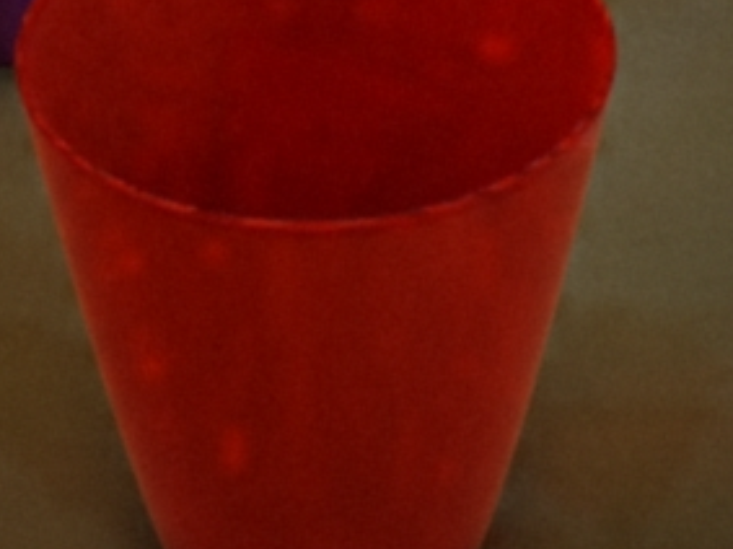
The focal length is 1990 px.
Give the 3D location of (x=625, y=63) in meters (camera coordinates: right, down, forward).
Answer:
(0.052, -0.042, 0.399)

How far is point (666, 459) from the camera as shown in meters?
0.32

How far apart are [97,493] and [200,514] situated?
42mm

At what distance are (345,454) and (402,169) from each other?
62 mm

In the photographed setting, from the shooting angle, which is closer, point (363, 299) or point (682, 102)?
point (363, 299)

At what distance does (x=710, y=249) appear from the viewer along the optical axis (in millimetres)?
356

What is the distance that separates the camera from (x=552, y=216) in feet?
0.80

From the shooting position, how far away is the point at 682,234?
0.36 meters

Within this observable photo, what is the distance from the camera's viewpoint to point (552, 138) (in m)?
0.28

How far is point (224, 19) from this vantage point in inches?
11.37

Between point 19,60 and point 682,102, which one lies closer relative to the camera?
point 19,60

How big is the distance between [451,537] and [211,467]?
4.0 centimetres

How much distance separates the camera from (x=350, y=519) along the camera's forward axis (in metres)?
0.27

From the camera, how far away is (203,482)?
267 millimetres

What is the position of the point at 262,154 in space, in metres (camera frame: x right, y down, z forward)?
(-0.016, -0.018, 0.304)

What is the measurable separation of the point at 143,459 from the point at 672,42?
0.571 ft

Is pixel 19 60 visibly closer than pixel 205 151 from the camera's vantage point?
Yes
